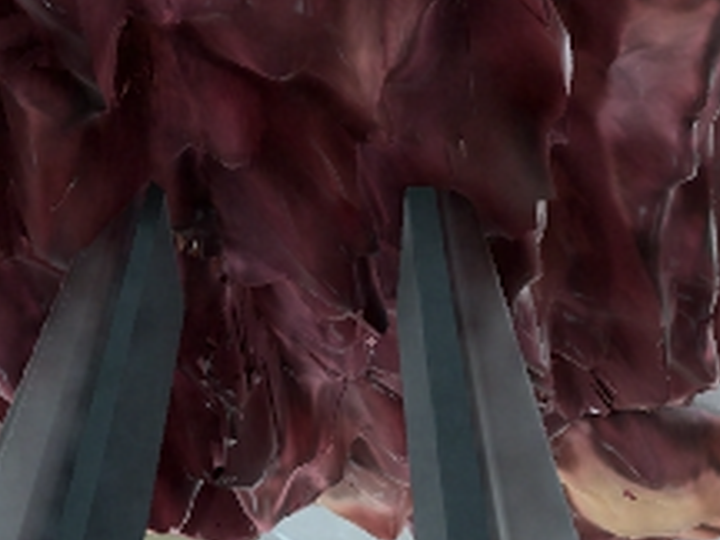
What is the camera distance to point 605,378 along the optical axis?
14.3 centimetres

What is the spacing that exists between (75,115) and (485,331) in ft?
0.14

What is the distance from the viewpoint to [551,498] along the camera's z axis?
0.06m

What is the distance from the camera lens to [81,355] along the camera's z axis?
0.235 ft

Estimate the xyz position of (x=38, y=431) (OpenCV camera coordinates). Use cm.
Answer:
(-2.6, 1.2, 6.6)

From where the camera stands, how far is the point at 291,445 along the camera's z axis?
0.454ft

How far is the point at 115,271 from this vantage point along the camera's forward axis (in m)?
0.08

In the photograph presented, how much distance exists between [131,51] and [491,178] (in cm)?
4.7

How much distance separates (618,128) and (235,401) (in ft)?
0.21

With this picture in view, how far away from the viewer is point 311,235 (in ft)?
0.30

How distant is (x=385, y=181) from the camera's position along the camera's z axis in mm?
96

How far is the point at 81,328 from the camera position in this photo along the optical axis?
7.3cm

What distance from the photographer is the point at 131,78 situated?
0.10 metres

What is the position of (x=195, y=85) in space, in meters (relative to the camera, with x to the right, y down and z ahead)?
(-0.019, -0.021, 0.090)

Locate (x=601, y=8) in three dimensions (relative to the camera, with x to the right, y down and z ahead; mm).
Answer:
(30, -33, 99)
